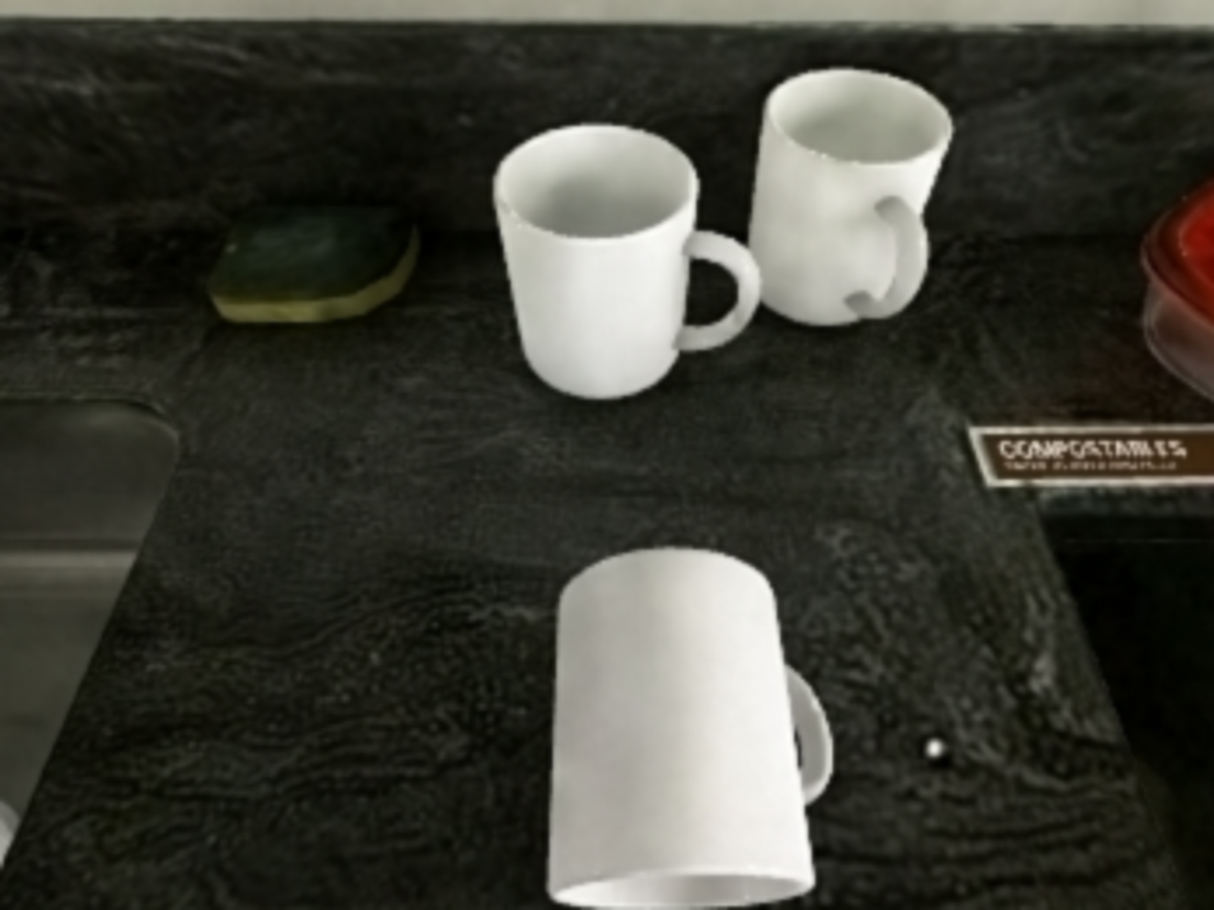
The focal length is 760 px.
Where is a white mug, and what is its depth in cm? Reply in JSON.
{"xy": [631, 673], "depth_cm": 19.9}
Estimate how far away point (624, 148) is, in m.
0.317
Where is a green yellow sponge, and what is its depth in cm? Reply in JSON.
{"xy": [274, 264], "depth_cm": 36.7}
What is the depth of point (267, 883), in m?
0.229
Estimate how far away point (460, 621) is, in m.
0.280
